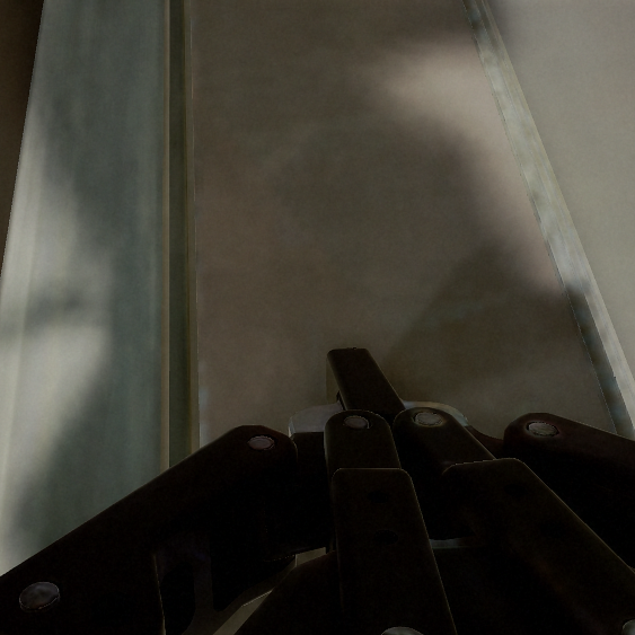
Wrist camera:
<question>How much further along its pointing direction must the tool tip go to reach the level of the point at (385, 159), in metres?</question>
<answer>0.062</answer>
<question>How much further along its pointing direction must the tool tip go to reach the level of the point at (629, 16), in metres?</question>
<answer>0.097</answer>
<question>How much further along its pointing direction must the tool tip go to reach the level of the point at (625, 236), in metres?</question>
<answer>0.034</answer>
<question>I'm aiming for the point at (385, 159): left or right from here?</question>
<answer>right</answer>
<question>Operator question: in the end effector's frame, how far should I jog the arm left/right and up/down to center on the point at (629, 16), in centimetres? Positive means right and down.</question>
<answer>+10.8, -9.1</answer>
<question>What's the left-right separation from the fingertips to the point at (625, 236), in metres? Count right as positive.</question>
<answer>+0.083</answer>
